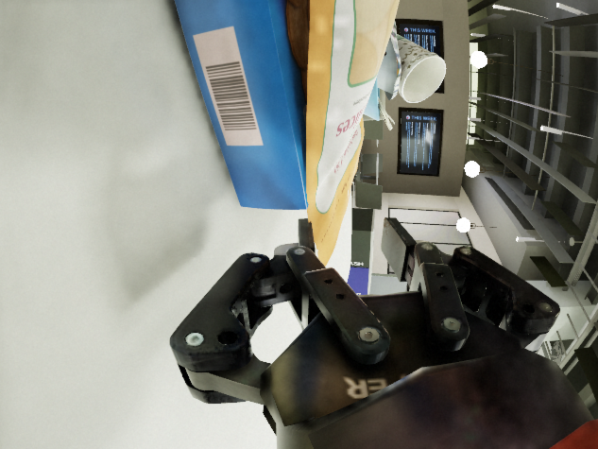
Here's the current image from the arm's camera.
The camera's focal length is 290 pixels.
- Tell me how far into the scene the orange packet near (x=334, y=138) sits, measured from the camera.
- 14 centimetres.
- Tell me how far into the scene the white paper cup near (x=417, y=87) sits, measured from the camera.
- 41 centimetres.
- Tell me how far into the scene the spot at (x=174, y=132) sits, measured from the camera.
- 10 centimetres.
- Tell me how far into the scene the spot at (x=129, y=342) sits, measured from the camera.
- 8 centimetres.
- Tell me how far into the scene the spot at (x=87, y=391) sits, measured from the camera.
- 6 centimetres.
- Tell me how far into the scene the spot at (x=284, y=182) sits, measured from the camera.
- 14 centimetres.
